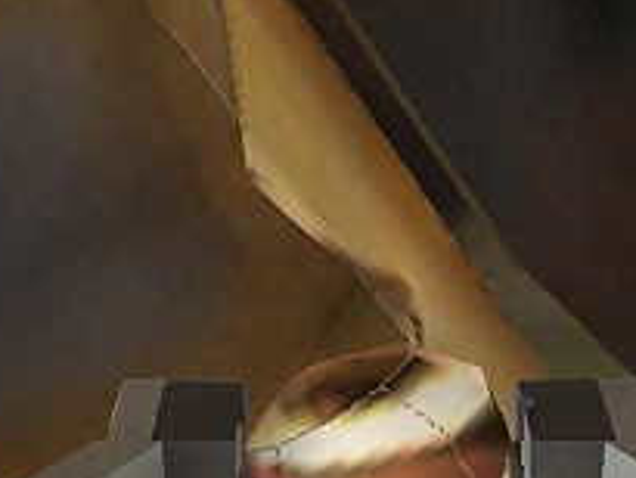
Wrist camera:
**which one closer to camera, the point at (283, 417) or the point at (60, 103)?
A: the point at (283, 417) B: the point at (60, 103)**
A

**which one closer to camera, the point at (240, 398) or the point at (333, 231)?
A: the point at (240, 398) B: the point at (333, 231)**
A

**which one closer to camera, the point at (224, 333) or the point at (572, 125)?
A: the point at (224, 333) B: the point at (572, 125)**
B

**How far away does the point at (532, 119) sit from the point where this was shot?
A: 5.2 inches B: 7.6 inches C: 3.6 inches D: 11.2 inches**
D

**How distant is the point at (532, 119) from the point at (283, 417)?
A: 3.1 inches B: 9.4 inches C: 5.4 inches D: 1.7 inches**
C

